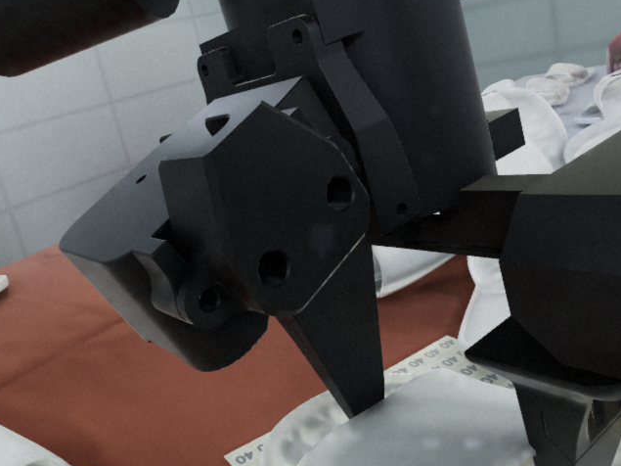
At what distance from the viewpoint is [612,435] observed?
156 millimetres

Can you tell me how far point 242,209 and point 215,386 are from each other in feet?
1.11

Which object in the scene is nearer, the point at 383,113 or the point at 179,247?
the point at 179,247

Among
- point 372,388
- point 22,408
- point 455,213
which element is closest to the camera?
point 455,213

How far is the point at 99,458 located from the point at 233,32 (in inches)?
11.73

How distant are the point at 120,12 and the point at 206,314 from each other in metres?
0.09

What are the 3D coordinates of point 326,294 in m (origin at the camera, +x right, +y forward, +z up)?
(0.005, 0.212, -0.021)

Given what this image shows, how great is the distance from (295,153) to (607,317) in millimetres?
54

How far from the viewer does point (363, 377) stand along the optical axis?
0.721 feet

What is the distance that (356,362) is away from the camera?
8.59 inches

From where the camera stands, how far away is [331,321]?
21.3cm

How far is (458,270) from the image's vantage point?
0.51m

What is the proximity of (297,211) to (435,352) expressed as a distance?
318mm

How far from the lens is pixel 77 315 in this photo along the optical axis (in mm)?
581

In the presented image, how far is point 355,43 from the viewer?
129mm

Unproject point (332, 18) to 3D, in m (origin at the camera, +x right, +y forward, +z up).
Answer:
(0.004, 0.122, 0.044)

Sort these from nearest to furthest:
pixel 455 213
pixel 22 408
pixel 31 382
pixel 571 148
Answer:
pixel 455 213 < pixel 22 408 < pixel 31 382 < pixel 571 148

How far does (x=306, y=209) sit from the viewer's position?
0.10m

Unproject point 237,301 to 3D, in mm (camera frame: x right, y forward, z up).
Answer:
(-12, 99, -11)

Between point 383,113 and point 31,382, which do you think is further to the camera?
point 31,382

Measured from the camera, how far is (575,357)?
106 mm

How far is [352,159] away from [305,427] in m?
0.17

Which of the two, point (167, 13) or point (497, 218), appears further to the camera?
point (167, 13)
